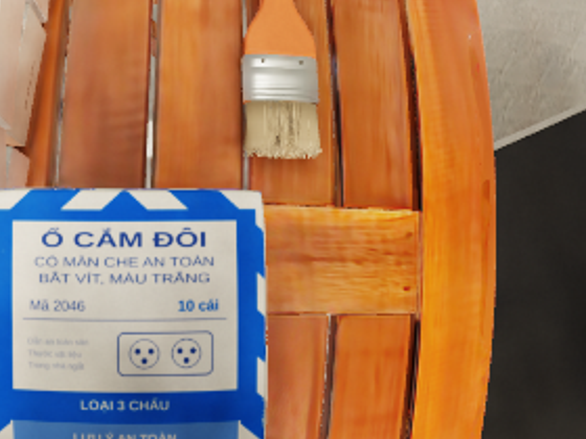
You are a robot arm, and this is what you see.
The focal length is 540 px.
Operator: Guess how far the point at 218,335 is from the lens. Use a full sentence.
Robot: The distance between the lens and the point at 218,335 is 0.142 m.
Operator: For the log: distance between the point at 373,130 and the point at 291,312? Use a full sentence.
Robot: The actual distance between the point at 373,130 and the point at 291,312 is close to 0.095 m.
Operator: Camera distance of the point at 291,312? Use a full sentence.
Robot: Relative to the camera, the point at 291,312 sits at a depth of 0.247 m.
Operator: Which has the larger depth value, the point at 486,103 or the point at 86,13? Use a full sentence.
Robot: Between the point at 486,103 and the point at 86,13, the greater distance from the camera belongs to the point at 486,103.
Operator: Estimate how far from the lens the point at 373,130 is. Use a full sentence.
Robot: The camera sees the point at 373,130 at a depth of 0.263 m.
Operator: From this vantage point, how far off is the point at 134,421? Use a full sentence.
Robot: In camera coordinates, the point at 134,421 has a depth of 0.133 m.
Operator: Camera-to-point at 394,247 range? Use a full sentence.
Robot: The z-distance from the camera to the point at 394,247 is 0.262 m.
Operator: how far is the point at 486,103 from the point at 394,247 in real life
Reply in plain English.
Robot: Straight-line distance, the point at 394,247 to the point at 486,103: 0.096 m.
